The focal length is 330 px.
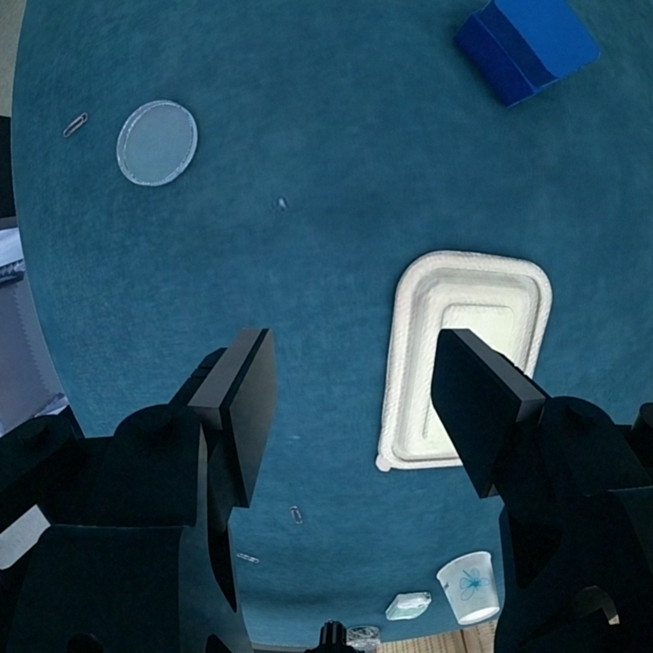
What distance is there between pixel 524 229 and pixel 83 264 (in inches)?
13.20

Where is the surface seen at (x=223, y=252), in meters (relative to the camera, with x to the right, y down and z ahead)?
(-0.068, -0.049, 0.209)

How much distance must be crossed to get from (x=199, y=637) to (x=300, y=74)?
23.9 cm

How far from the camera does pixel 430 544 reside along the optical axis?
31.2 centimetres

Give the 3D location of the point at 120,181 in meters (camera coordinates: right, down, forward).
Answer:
(-0.148, -0.105, 0.190)

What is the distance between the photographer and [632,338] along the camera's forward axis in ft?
0.742

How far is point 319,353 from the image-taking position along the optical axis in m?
0.232

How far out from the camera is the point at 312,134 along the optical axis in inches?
7.21

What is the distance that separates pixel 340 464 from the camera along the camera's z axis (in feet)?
0.875

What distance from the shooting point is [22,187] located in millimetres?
185

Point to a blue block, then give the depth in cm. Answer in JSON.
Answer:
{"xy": [511, 52], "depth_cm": 12.4}

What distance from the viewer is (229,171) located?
191mm

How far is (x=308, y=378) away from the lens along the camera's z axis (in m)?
0.239

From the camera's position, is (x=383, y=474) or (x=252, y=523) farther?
(x=252, y=523)

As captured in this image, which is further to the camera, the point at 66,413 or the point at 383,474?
the point at 66,413

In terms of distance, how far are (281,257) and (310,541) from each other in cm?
29.6

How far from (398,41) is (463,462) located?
0.239 meters

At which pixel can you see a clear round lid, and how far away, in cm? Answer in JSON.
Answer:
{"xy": [155, 127], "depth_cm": 17.7}

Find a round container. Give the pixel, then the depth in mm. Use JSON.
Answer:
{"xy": [363, 635], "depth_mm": 389}
